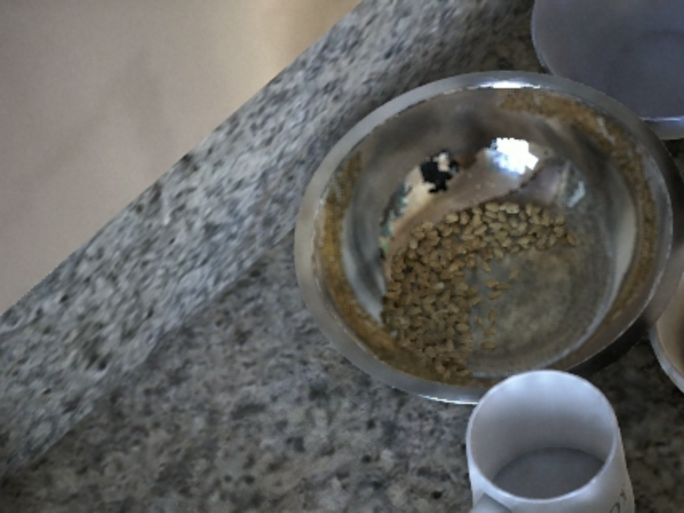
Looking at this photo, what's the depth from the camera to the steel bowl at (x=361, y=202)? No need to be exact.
5 feet.
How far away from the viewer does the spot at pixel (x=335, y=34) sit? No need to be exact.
5 feet.
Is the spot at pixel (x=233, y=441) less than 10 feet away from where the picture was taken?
Yep.
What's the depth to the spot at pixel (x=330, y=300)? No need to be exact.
5 feet.
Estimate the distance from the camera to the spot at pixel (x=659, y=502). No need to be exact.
5 feet.
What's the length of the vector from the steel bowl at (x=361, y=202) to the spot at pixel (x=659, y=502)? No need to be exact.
1 foot.
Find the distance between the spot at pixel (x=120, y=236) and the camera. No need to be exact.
5 feet.
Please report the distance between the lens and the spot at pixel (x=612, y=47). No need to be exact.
6 feet.
